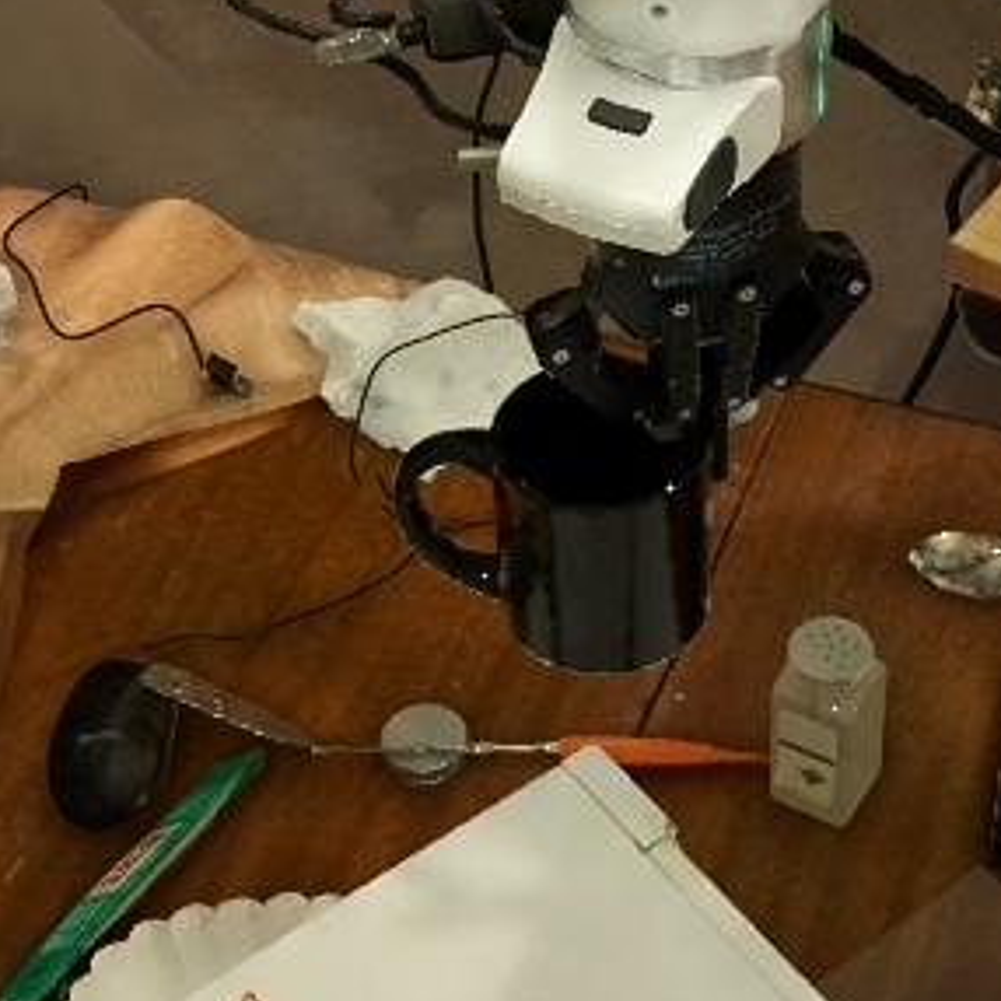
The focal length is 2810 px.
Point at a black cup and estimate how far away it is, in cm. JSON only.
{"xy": [642, 596], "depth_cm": 105.9}
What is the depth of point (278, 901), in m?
1.258
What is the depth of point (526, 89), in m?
2.971
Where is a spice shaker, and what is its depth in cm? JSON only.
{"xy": [820, 726], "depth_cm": 129.5}
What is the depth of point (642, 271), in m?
0.967
